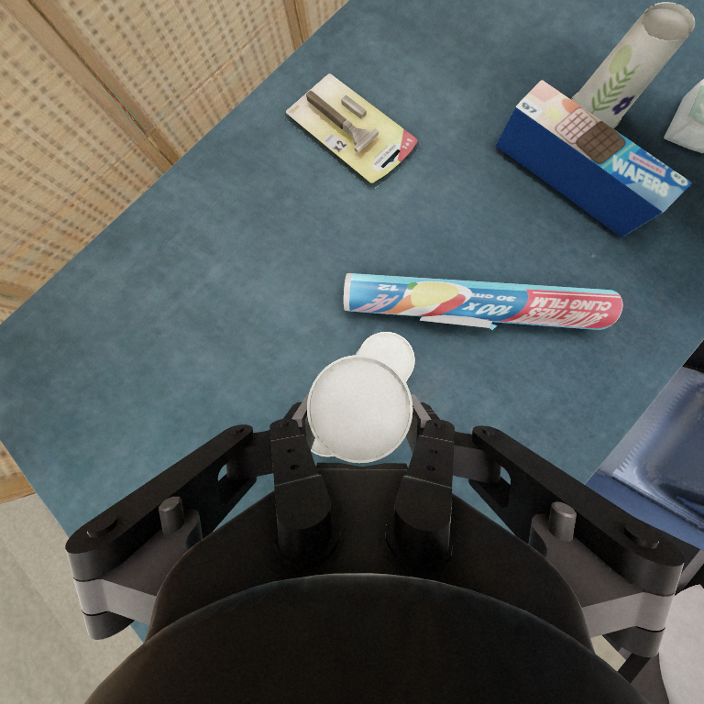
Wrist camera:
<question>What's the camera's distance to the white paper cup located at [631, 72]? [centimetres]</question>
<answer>roughly 28.1 cm</answer>
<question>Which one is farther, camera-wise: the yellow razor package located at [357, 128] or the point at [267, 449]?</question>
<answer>the yellow razor package located at [357, 128]</answer>
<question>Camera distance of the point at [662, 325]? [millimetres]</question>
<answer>roughly 296 mm</answer>
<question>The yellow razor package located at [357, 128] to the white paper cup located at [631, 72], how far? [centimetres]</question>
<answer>roughly 31.7 cm</answer>
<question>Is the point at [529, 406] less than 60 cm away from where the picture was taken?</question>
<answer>yes</answer>
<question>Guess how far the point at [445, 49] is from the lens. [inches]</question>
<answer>roughly 14.7 in</answer>
